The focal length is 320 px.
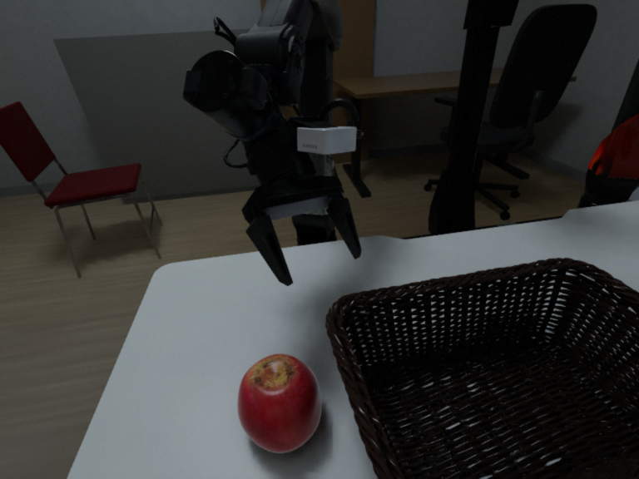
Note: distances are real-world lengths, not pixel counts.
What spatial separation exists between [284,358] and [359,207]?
202.7 centimetres

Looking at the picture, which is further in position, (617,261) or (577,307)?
(617,261)

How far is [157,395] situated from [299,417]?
180 mm

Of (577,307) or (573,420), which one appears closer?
(573,420)

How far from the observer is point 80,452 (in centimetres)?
30.5

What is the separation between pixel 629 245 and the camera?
0.54 meters

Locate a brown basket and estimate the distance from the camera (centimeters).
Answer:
[521, 340], 36.2 centimeters

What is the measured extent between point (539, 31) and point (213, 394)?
1948mm

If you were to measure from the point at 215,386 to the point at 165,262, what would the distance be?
65.35 inches

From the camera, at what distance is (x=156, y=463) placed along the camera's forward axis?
0.29 metres

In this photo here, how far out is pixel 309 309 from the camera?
0.45 metres

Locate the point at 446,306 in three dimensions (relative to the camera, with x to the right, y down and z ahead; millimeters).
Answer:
(129, 68, 326)

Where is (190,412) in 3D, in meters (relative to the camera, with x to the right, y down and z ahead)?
(-0.134, 0.179, 0.333)

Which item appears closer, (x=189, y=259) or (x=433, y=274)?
(x=433, y=274)

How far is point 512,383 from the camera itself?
0.33m

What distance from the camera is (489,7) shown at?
0.52 metres

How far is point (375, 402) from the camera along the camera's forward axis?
0.32 metres

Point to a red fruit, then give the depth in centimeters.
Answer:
(294, 403), 26.9 centimeters

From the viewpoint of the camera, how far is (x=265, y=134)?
33.6cm
